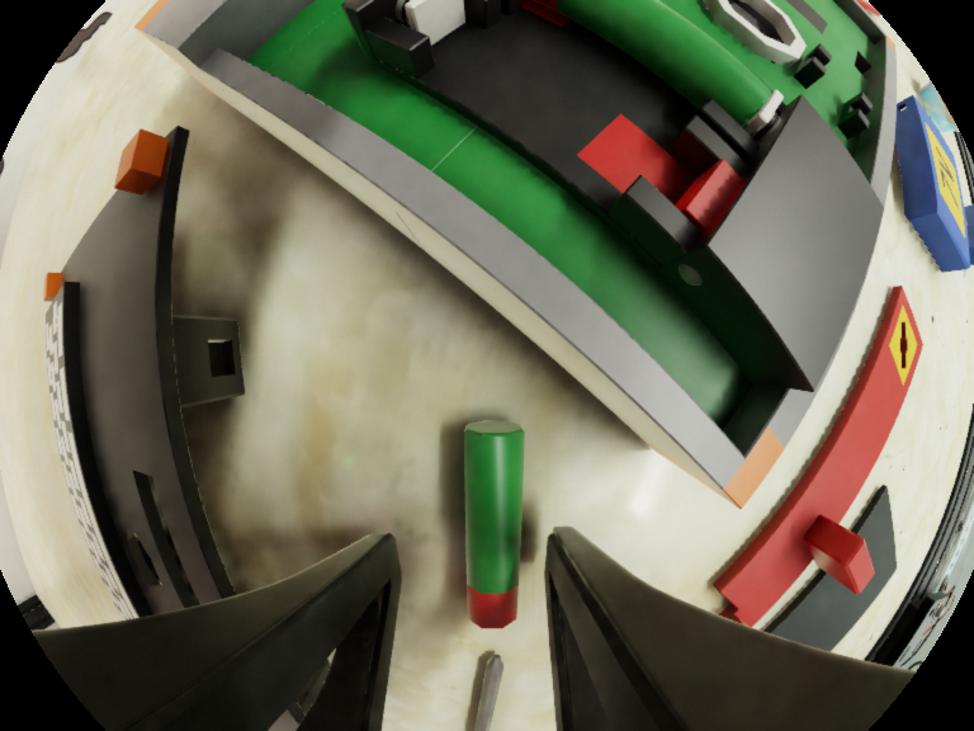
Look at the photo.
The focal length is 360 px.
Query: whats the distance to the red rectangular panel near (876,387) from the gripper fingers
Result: approx 14.2cm
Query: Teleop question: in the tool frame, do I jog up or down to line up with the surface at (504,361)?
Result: up
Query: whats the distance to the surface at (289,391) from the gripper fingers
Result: approx 5.8cm
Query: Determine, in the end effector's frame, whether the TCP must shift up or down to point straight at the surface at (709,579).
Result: down
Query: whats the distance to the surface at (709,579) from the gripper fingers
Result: approx 7.6cm
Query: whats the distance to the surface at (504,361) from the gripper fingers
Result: approx 4.5cm
